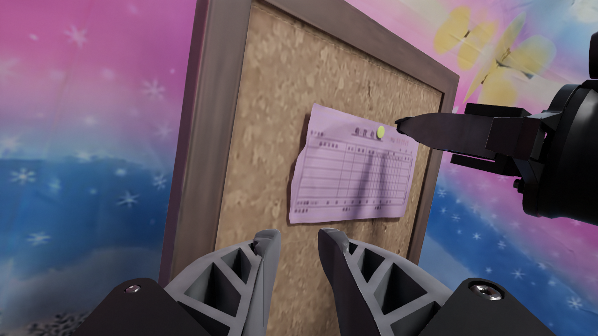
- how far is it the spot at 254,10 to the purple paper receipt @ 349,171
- The actual distance between the spot at 254,10 and the purple paper receipt @ 349,171 is close to 139 mm.
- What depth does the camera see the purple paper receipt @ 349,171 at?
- Measured from the camera, the purple paper receipt @ 349,171 is 261 mm away.
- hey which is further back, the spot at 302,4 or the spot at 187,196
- Measured from the camera, the farther of the spot at 302,4 and the spot at 187,196 is the spot at 302,4.
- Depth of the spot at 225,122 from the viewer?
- The spot at 225,122 appears at a camera distance of 176 mm.
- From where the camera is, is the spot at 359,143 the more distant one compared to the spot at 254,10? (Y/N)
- Y
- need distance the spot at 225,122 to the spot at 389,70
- The actual distance between the spot at 225,122 and the spot at 389,70 is close to 165 mm.
